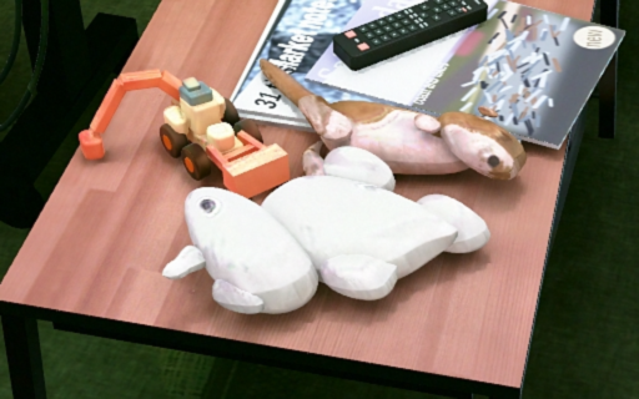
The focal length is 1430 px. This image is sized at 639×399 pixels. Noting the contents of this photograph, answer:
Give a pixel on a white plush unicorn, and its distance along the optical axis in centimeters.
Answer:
[323,232], 117.8 centimeters

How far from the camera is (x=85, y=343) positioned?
5.867 feet

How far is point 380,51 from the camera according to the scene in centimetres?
139.8

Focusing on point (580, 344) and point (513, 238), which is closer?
point (513, 238)

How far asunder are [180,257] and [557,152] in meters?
0.379

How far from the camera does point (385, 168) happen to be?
1.232m

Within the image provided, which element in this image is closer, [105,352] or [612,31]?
[612,31]

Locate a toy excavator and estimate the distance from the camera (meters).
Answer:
(265, 167), 1.282 meters

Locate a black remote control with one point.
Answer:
[438,14]

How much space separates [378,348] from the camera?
1155 mm

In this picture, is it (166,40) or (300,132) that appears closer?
(300,132)

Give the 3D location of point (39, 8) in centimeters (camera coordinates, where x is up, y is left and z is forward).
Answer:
(25.0, 36.6, 187.3)

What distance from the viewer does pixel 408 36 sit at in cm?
140.7

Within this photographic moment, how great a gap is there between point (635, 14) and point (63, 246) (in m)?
1.284

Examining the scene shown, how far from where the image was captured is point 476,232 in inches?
47.46

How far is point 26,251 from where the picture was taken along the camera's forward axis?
125.1cm

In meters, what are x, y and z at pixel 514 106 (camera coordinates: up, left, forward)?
(0.087, -0.184, 1.349)

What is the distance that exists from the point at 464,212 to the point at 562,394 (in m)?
0.565

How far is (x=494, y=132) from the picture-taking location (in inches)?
49.92

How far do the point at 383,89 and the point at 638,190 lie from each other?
702 millimetres
